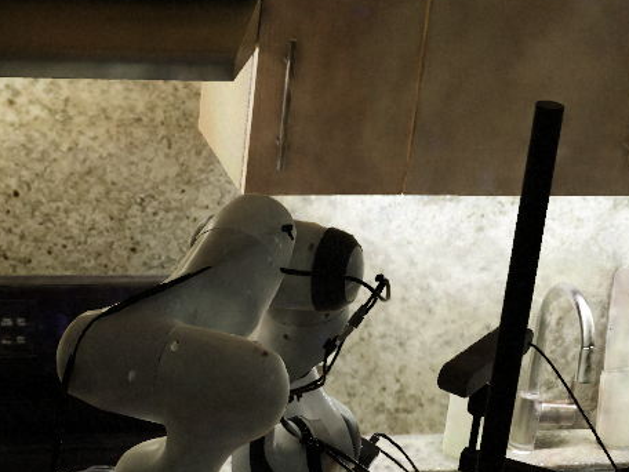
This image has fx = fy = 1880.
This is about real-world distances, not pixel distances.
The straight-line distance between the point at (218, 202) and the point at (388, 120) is 43cm.
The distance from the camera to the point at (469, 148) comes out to 289cm.
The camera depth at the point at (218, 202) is 314cm.
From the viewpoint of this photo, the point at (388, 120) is 284cm away.
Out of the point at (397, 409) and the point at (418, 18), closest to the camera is the point at (418, 18).
